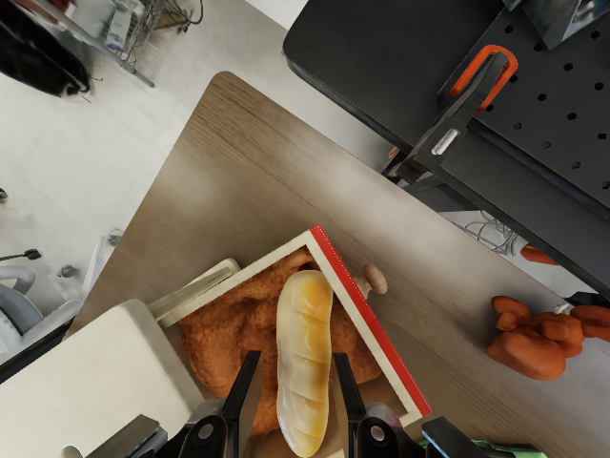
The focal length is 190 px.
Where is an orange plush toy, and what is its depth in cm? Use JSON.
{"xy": [533, 339], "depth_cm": 13.7}
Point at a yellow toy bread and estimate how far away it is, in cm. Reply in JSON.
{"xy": [302, 407], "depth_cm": 9.6}
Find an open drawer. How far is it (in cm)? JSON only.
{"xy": [411, 398], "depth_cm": 9.6}
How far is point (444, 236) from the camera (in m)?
0.171
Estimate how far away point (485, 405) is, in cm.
17.5
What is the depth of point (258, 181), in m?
0.188
